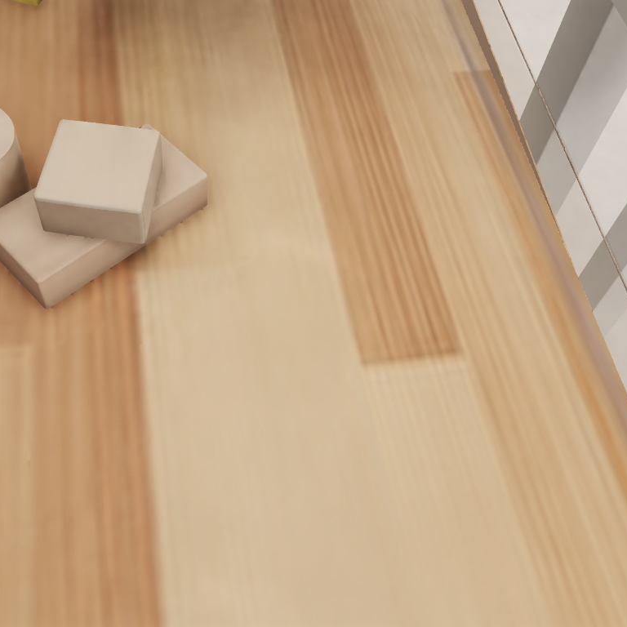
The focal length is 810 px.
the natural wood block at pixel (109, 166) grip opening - 31 mm
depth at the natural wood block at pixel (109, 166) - 217 mm
